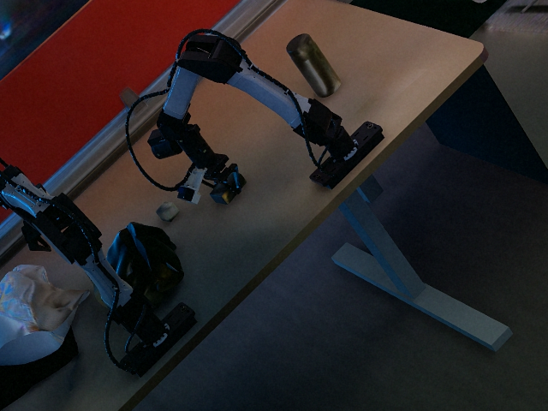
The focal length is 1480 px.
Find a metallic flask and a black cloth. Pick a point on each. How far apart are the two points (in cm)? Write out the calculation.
Metallic flask: pixel (315, 62), depth ≈ 372.2 cm
Black cloth: pixel (24, 374), depth ≈ 360.9 cm
Gap across the image ≈ 104.7 cm
Depth gap = 372.2 - 360.9 = 11.3 cm
Distance = sqrt(gap across the image^2 + depth gap^2) = sqrt(104.7^2 + 11.3^2) = 105.3 cm
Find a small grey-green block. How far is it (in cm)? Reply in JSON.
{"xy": [164, 210], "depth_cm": 374.3}
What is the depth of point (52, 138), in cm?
411.0
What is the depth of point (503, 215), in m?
4.28
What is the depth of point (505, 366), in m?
3.83
